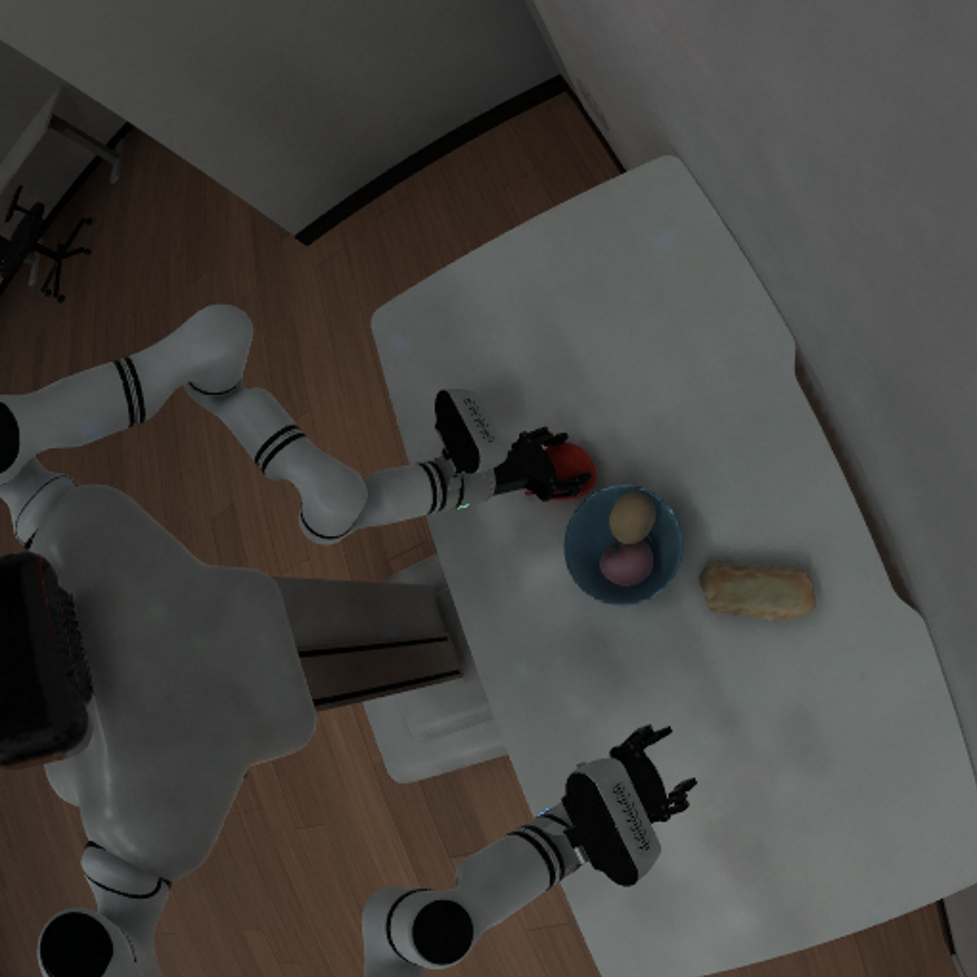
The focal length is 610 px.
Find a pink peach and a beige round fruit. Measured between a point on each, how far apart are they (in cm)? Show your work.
Pink peach: pixel (635, 571), depth: about 75.3 cm
Beige round fruit: pixel (635, 516), depth: about 73.3 cm
Offset across the image: about 6.8 cm
Depth offset = 75.3 - 73.3 = 2.0 cm
Straight-line distance = sqrt(offset across the image^2 + depth offset^2) = sqrt(6.8^2 + 2.0^2) = 7.1 cm
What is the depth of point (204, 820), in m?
0.393
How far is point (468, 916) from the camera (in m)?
0.358
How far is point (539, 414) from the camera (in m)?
0.877
